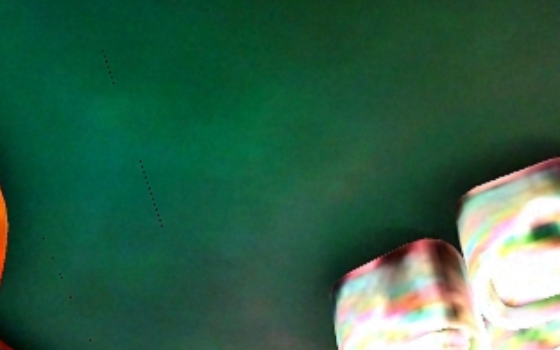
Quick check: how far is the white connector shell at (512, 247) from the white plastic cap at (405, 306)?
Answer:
0.027 m
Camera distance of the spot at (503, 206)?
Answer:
0.209 m
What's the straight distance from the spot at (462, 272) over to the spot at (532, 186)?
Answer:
0.025 m
